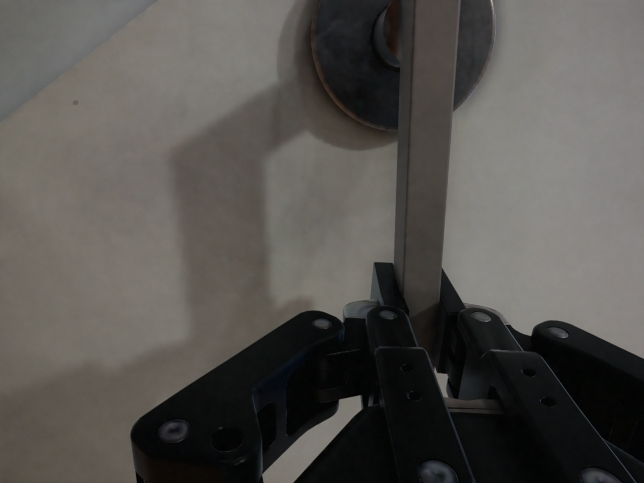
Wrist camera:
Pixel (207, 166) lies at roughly 8 in from the camera.
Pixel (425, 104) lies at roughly 5 in from the camera.
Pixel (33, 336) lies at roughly 9 in from the camera.
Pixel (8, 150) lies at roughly 7 in from the camera.
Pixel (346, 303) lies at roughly 8 in from the camera.
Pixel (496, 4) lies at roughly 7 in from the camera.
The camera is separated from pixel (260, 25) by 7 in.
